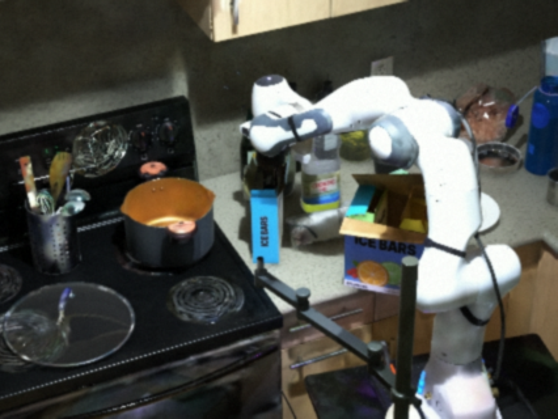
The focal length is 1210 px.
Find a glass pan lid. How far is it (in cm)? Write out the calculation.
Pixel: (77, 339)
Edge pixels: (2, 324), (134, 324)
Size in pixels = 134 - 2 = 132 px
True size ≈ 30.8 cm
Distance = focal length * true size / size in pixels = 1210 * 30.8 / 132 = 282.3 cm
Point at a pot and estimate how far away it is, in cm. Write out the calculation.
Pixel: (159, 218)
Edge pixels: (124, 199), (213, 241)
Size in pixels = sqrt((213 - 124)^2 + (241 - 199)^2) = 98 px
True size ≈ 25.0 cm
Distance = focal length * true size / size in pixels = 1210 * 25.0 / 98 = 308.7 cm
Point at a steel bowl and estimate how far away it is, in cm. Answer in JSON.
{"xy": [490, 152], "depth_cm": 351.4}
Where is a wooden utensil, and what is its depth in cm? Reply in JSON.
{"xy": [60, 165], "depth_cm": 297.4}
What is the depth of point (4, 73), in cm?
302.5
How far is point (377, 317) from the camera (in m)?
3.156
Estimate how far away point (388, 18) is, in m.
3.401
